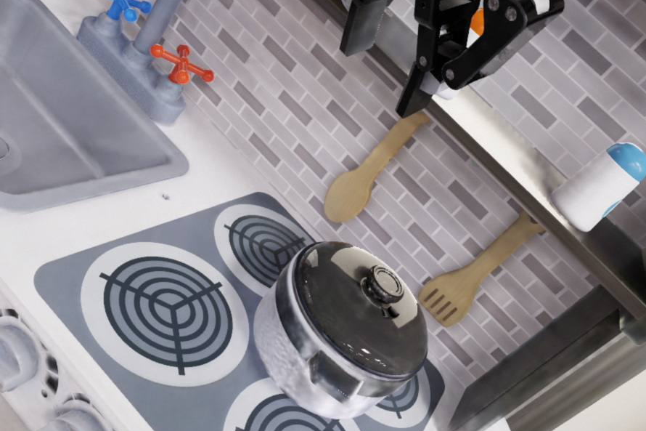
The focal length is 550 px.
Report the point-to-point distance between the wooden utensil at (x=448, y=308) and the dark pot lid at (x=357, y=316).
[A] 6.5 inches [B] 12.8 inches
-> A
how long is the dark pot lid at (x=357, y=316) actually, not in the image
[A] 19.5 inches [B] 4.7 inches [C] 9.6 inches [D] 2.3 inches
-> B
